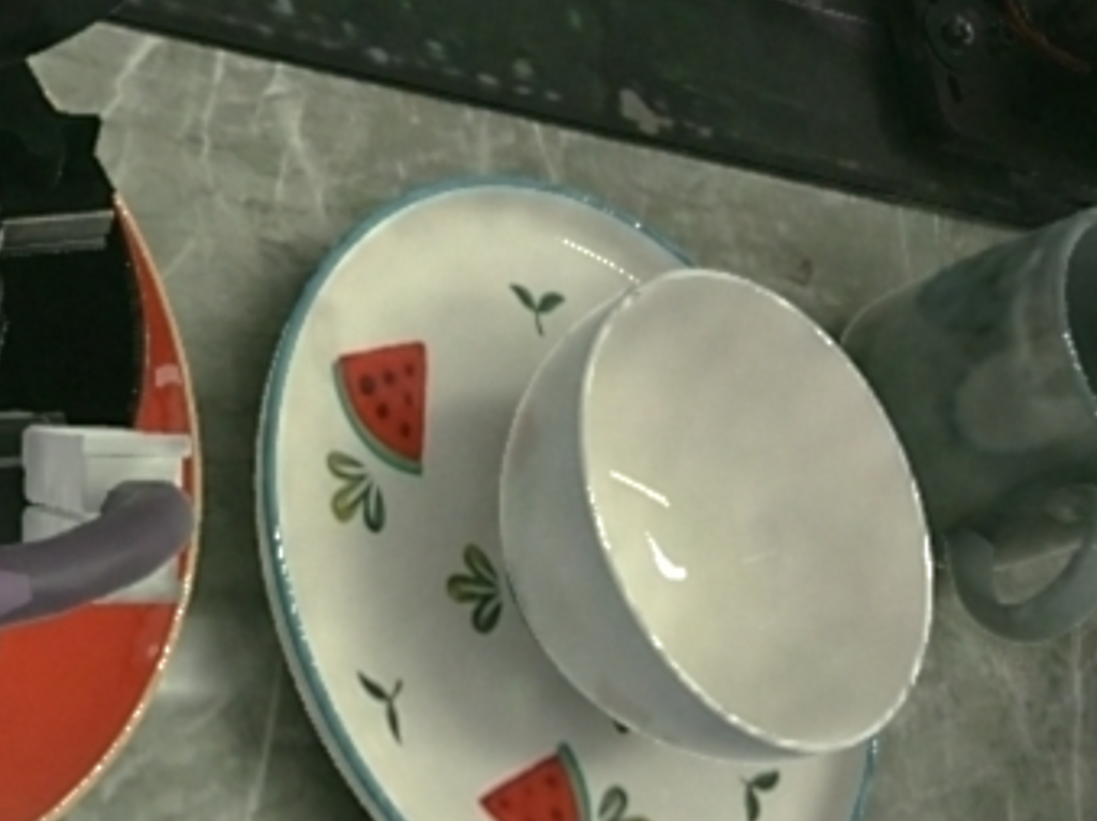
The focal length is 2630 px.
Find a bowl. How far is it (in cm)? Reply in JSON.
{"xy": [673, 452], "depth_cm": 68.2}
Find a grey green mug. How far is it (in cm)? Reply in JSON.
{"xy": [1079, 446], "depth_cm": 70.8}
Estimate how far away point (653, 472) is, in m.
0.681
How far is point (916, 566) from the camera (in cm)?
65.6
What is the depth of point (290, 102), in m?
0.685
